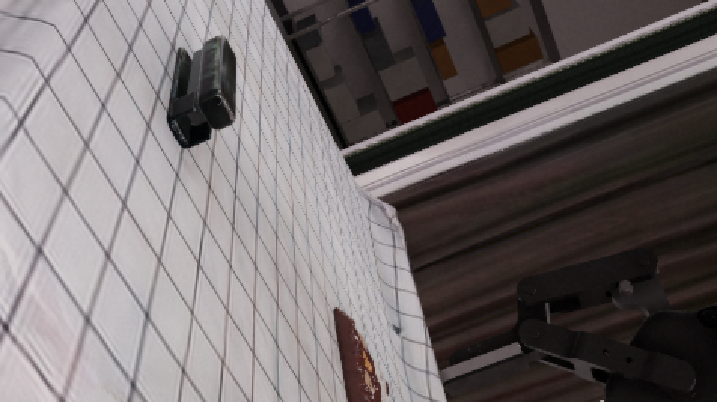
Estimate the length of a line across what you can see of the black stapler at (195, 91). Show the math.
True size ≈ 4.6 cm
Opposite edges: (170, 91), (236, 91)
Size in the image = 236 − 170 = 66 px
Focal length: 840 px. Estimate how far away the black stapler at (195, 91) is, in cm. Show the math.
Depth = focal length × true size / size in the image = 840 × 4.6 / 66 = 58.5 cm
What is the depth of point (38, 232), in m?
0.344
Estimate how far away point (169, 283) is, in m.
0.454
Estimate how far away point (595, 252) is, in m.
1.174
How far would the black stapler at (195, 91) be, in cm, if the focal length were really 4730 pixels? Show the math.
Depth = focal length × true size / size in the image = 4730 × 4.6 / 66 = 329.7 cm
